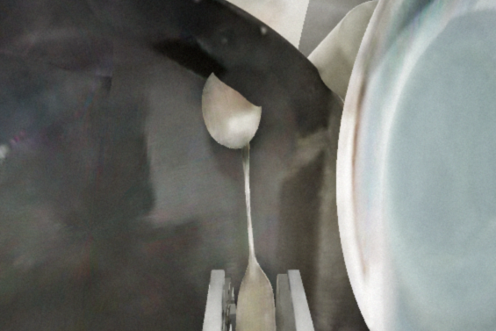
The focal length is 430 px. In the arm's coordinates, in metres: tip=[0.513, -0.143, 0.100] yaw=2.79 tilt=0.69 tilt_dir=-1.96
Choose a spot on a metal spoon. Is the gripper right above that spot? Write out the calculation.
Metal spoon: pixel (258, 326)
Where the gripper would land: (247, 281)
Gap right in the image: about 0.004 m
Gap up in the image: about -0.018 m
Image right, in the arm's axes = (cos(yaw), sin(yaw)) = (cos(2.79), sin(2.79)) = (-0.939, 0.344)
Image up, in the arm's axes = (-sin(yaw), cos(yaw)) = (-0.344, -0.939)
Move = gap right * image right + gap up * image up = 0.004 * (-0.939, 0.344) + (-0.018) * (-0.344, -0.939) = (0.002, 0.018) m
New position = tip + move = (0.513, -0.143) + (0.002, 0.018) = (0.515, -0.125) m
Distance to move = sqrt(0.002^2 + 0.018^2) = 0.018 m
Lined up (within 0.02 m)? 0.018 < 0.02, so yes
